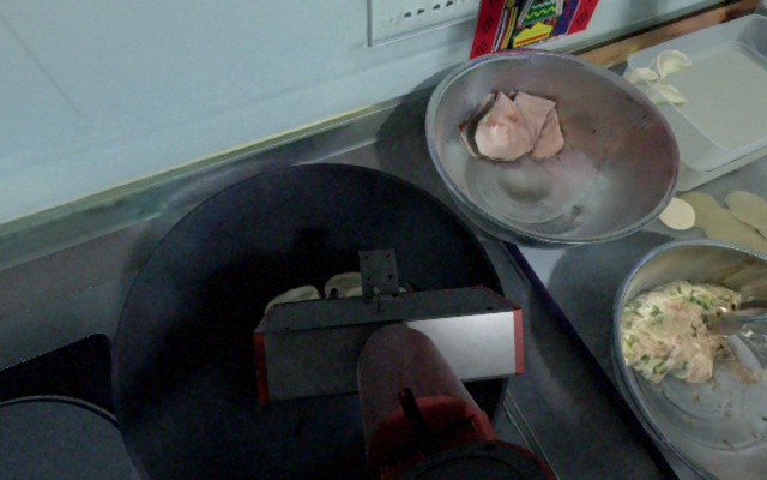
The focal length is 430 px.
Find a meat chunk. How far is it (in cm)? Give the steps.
Pixel: (490, 139)
Endpoints: (488, 111), (513, 160)
Size in pixels = sqrt((513 - 488)^2 + (160 - 111)^2) = 55 px
Physical size: about 7.8 cm
Distance from the camera = focal length * physical size / size in pixels = 430 * 7.8 / 55 = 61.0 cm
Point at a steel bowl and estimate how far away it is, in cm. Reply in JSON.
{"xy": [547, 209], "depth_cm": 59.1}
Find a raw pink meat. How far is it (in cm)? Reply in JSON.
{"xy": [554, 139], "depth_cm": 63.0}
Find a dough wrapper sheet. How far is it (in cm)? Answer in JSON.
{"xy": [749, 203], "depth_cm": 60.2}
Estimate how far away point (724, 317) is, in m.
0.49
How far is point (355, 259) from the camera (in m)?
0.49
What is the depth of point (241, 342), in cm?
44.5
